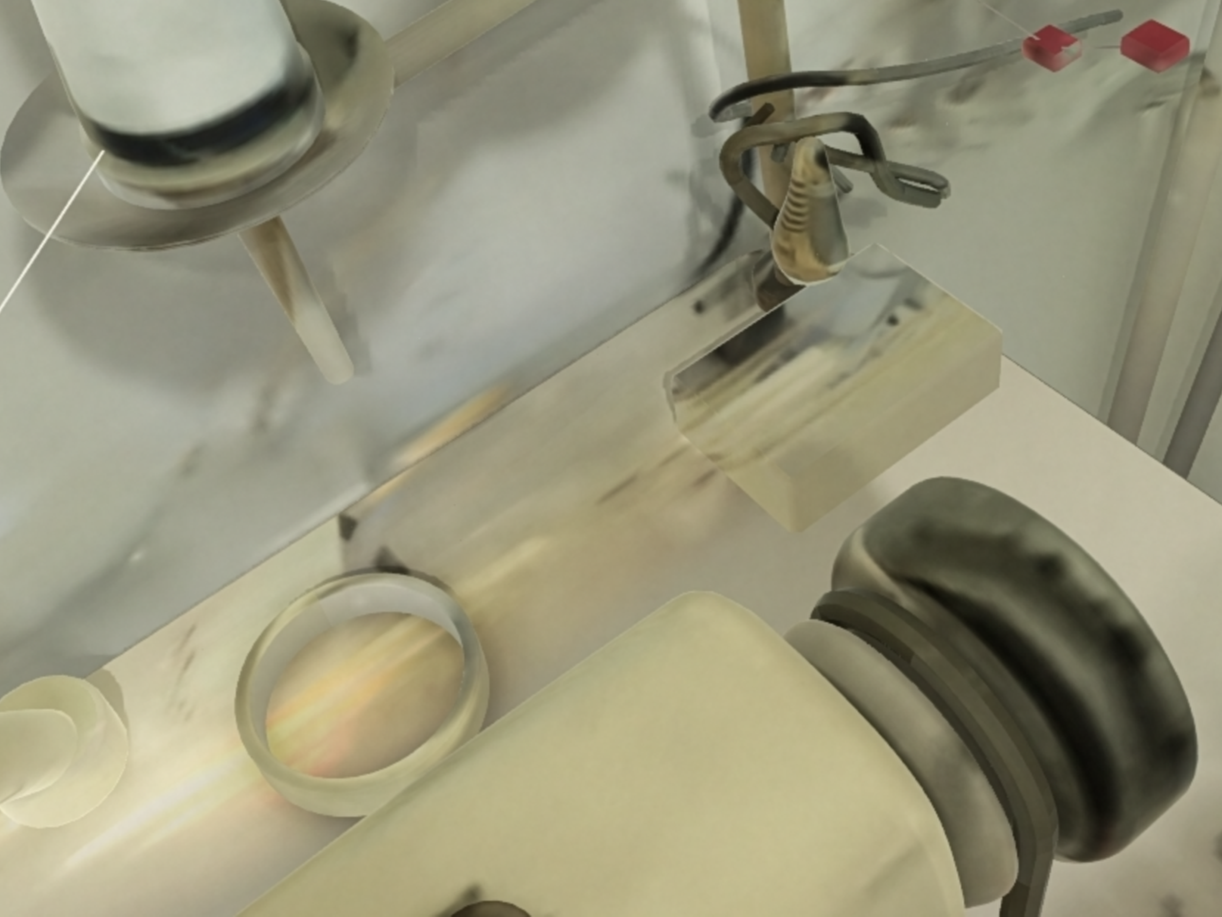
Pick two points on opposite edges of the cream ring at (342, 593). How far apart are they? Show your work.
Physical size ≈ 9.3 cm
Edges: (255, 763), (464, 611)
Apparent size = √((464 − 255)² + (763 − 611)²) = 258 px
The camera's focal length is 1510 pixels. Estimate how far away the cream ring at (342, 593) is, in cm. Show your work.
Distance from the camera = focal length × physical size ÷ apparent size = 1510 × 9.3 ÷ 258 = 54.4 cm
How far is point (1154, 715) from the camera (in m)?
0.330
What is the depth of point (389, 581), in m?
0.590
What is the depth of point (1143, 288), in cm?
100.9
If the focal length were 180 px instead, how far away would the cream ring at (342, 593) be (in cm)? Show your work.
Distance from the camera = focal length × physical size ÷ apparent size = 180 × 9.3 ÷ 258 = 6.5 cm
